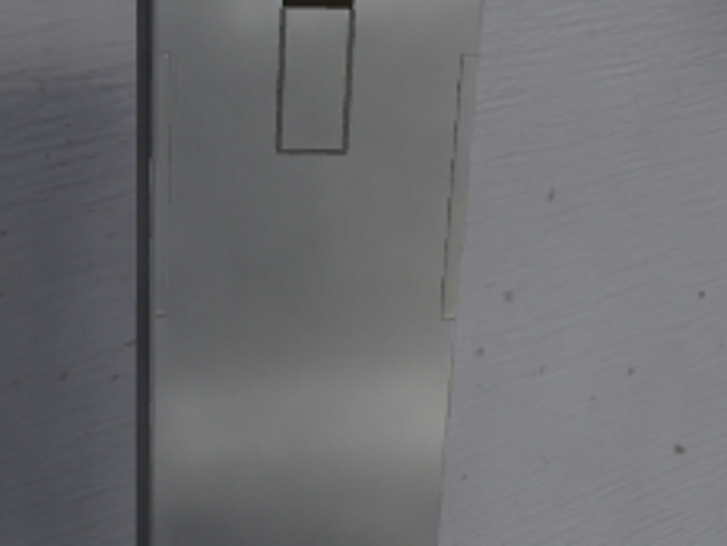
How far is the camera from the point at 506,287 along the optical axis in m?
0.244

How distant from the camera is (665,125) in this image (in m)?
0.265

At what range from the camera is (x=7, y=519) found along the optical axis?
182mm

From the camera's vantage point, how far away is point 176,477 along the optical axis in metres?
0.086

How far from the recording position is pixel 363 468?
0.289ft

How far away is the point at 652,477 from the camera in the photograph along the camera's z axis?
0.279 meters

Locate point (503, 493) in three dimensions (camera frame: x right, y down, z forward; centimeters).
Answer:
(3.1, 5.1, 25.1)

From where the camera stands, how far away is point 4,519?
18.2 centimetres

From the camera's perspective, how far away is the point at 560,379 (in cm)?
25.7

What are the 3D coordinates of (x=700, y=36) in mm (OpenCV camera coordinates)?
(74, -52, 267)

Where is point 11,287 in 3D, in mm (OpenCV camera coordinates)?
(-60, 2, 178)

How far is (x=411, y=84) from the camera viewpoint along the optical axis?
0.083 metres
